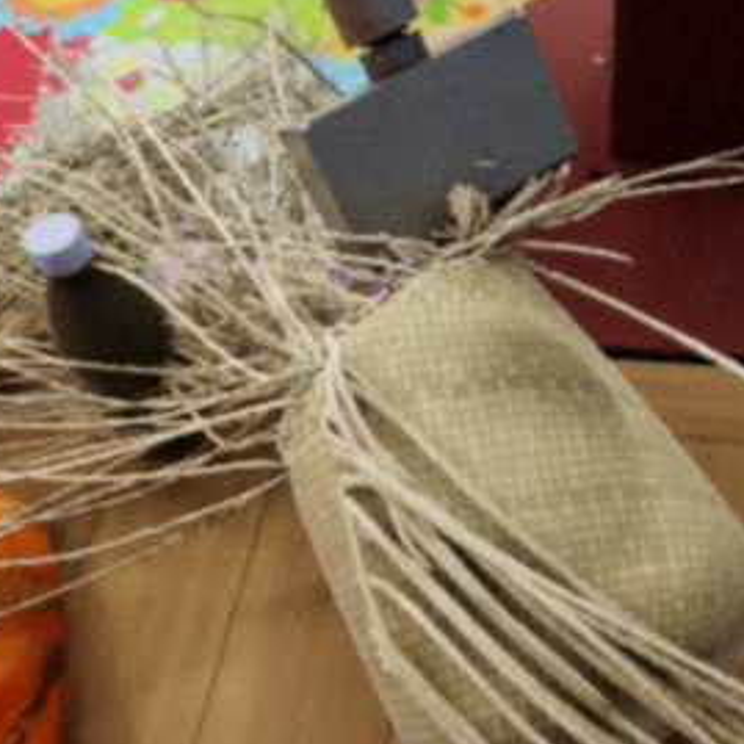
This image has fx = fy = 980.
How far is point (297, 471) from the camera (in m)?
0.45
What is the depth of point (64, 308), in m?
0.57
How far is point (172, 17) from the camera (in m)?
1.75
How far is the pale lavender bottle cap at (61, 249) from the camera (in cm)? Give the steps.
Real span ~ 3.6 cm
Edges: (41, 218), (75, 270)
Span in pixels = sqrt((75 - 41)**2 + (270 - 218)**2) = 62 px
Distance = focal length * real span / span in pixels = 980 * 3.6 / 62 = 56.9 cm
